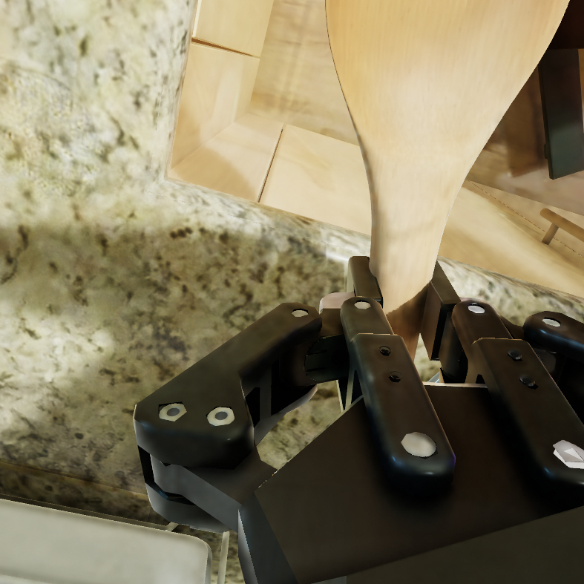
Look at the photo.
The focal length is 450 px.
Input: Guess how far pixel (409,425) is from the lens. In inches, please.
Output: 3.1
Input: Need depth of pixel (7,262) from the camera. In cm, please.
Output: 24.1
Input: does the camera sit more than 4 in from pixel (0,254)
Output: yes
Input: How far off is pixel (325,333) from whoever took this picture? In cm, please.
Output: 12.4
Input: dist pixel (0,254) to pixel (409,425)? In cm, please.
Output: 24.4
